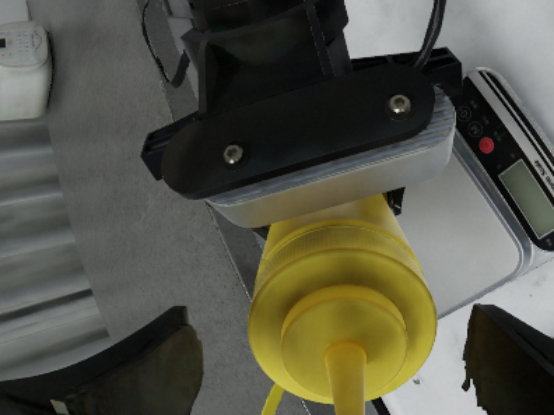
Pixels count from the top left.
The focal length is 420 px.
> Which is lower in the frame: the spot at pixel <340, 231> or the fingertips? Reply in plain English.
The fingertips are lower in the frame.
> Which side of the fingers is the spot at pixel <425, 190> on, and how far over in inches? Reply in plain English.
For the spot at pixel <425, 190>: 2.8 inches right.
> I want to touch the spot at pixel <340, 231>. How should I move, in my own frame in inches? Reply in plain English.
Roughly 0.1 inches right, 1.1 inches up and 0.7 inches forward.
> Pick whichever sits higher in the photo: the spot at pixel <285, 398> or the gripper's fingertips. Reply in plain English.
In the photo, the gripper's fingertips appear higher than the spot at pixel <285, 398>.
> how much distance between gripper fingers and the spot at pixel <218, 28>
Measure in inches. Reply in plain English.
That's about 4.5 inches.
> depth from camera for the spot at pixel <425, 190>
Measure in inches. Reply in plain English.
Somewhere near 12.3 inches.
